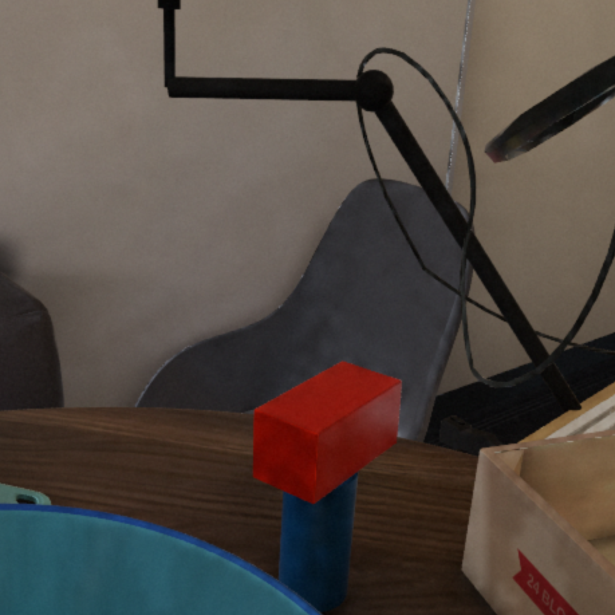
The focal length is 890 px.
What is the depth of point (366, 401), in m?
0.340
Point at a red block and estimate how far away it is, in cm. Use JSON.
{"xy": [291, 445], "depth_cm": 32.3}
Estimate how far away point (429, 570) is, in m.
0.391
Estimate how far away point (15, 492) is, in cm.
41.5
